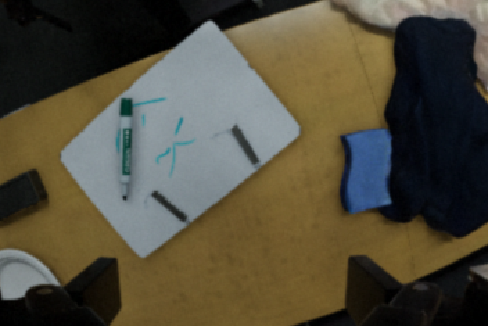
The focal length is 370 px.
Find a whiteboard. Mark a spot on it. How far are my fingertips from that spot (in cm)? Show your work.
Where the fingertips would meet: at (232, 274), depth ≈ 13.9 cm
Whiteboard: at (211, 108), depth ≈ 49.2 cm
Ahead = object depth - fingertip depth = 49.2 - 13.9 = 35.3 cm
Right of the fingertips ≈ -2.6 cm
Down from the fingertips ≈ -8.4 cm
Straight-line distance = sqrt(ahead^2 + right^2 + down^2) = sqrt(35.3^2 + (-2.6)^2 + (-8.4)^2) = 36.4 cm
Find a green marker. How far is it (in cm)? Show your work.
Pixel: (125, 129)
Edge pixels: (126, 116), (126, 201)
Apparent span = 201 - 116 = 85 px
Actual span ≈ 11.9 cm
Depth = focal length * actual span / apparent span = 370 * 11.9 / 85 = 51.8 cm
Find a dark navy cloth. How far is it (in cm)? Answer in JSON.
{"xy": [431, 175], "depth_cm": 43.6}
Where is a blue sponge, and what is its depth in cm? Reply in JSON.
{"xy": [370, 193], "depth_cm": 47.4}
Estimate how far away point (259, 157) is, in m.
0.493
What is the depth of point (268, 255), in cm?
50.8
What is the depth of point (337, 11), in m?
0.486
